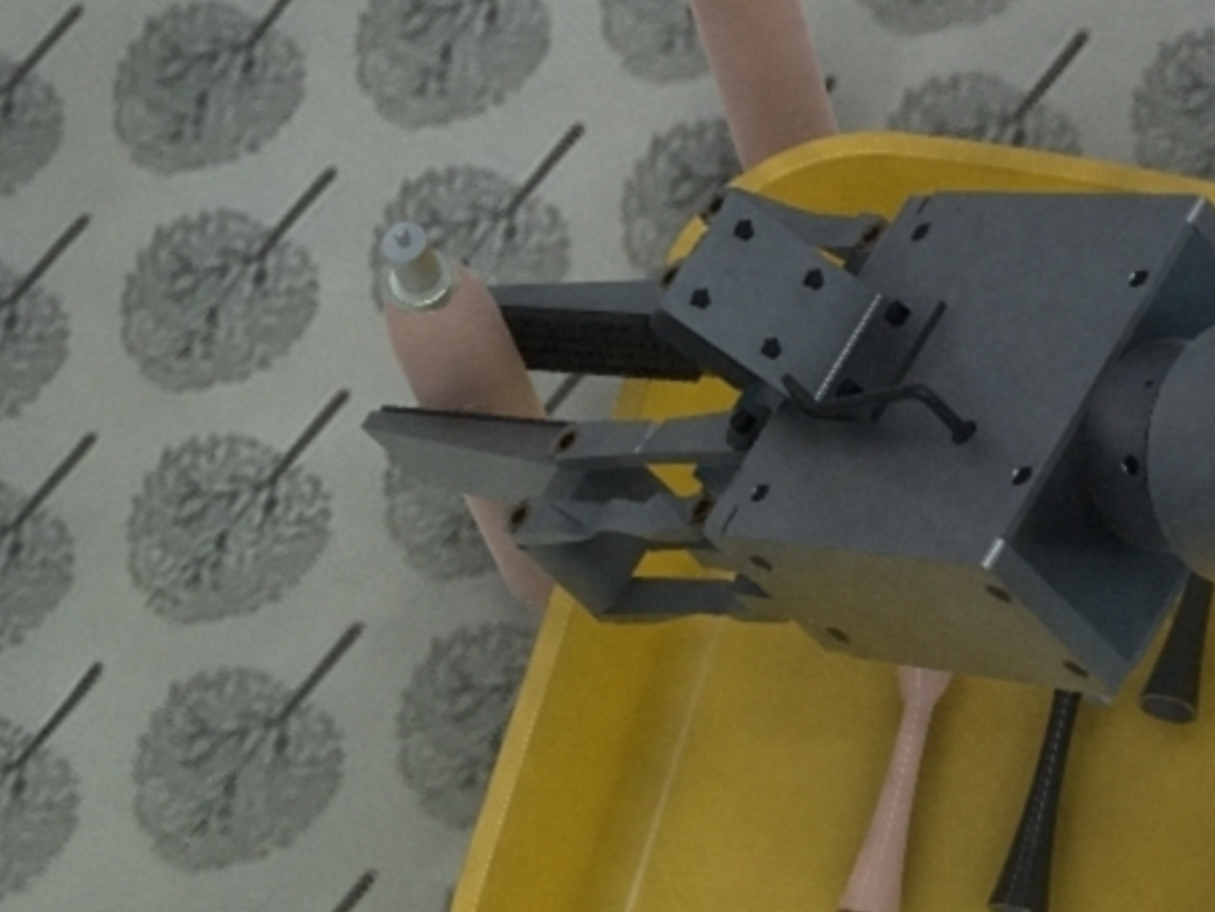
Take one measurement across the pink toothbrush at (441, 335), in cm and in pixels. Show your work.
True span: about 2.3 cm
Endpoints: (395, 356), (498, 310)
Apparent span = sqrt((498 - 395)^2 + (356 - 310)^2) = 113 px
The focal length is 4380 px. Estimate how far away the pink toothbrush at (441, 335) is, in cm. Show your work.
Distance from the camera = focal length * true span / apparent span = 4380 * 2.3 / 113 = 89.2 cm
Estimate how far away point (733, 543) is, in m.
0.81
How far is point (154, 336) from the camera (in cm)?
106.9
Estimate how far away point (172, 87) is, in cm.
110.2
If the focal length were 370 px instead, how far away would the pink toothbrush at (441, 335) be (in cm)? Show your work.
Distance from the camera = focal length * true span / apparent span = 370 * 2.3 / 113 = 7.5 cm
